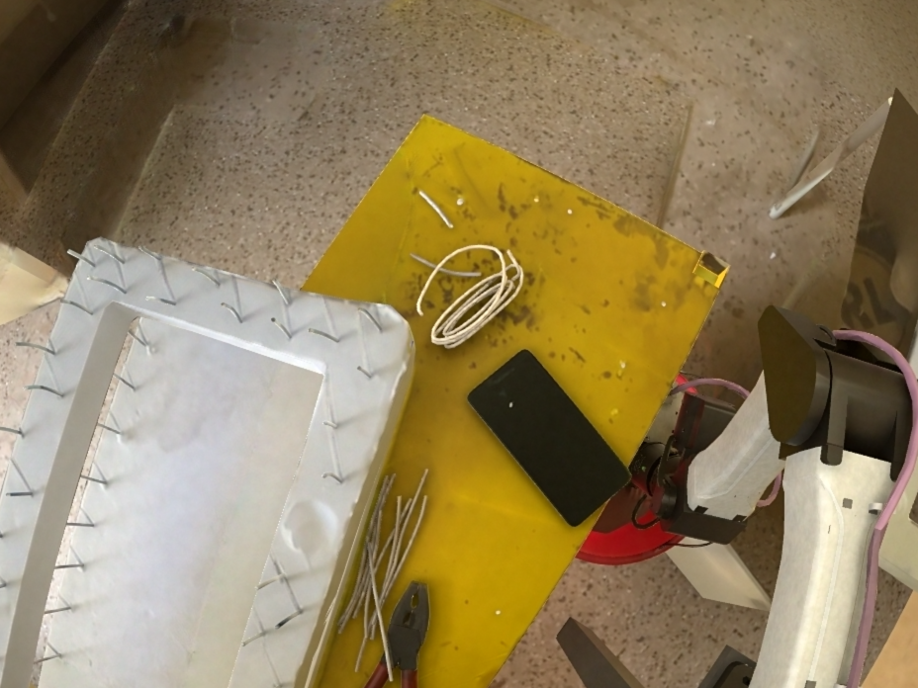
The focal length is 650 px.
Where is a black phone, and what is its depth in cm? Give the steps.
Location: (594, 475)
Endpoints: (495, 371), (604, 503)
Apparent span = sqrt((604 - 495)^2 + (503 - 371)^2) = 171 px
True span: about 14.5 cm
Distance = focal length * true span / apparent span = 650 * 14.5 / 171 = 55.1 cm
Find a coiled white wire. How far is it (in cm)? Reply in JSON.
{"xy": [451, 322], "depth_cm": 55.1}
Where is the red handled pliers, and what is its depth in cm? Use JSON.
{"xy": [407, 649], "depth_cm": 50.5}
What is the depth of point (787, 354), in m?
0.358
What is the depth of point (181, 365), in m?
0.549
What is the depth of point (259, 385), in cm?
53.7
